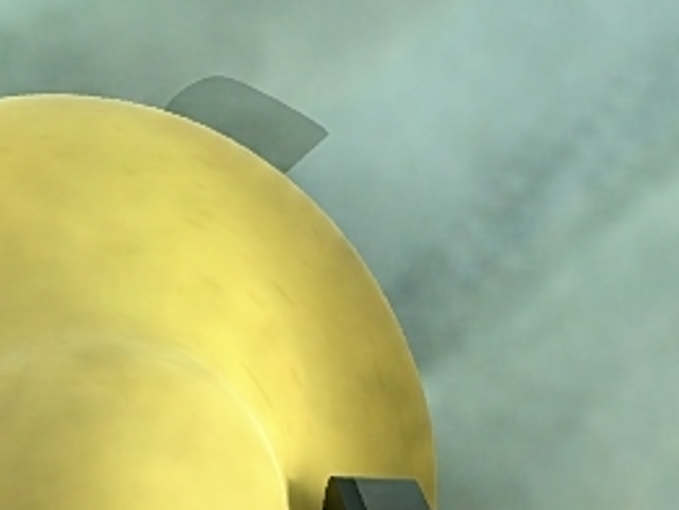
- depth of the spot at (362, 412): 168mm
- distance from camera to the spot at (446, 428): 222mm
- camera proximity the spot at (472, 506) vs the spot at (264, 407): the spot at (264, 407)
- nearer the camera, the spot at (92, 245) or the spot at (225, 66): the spot at (92, 245)
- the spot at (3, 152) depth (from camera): 167mm
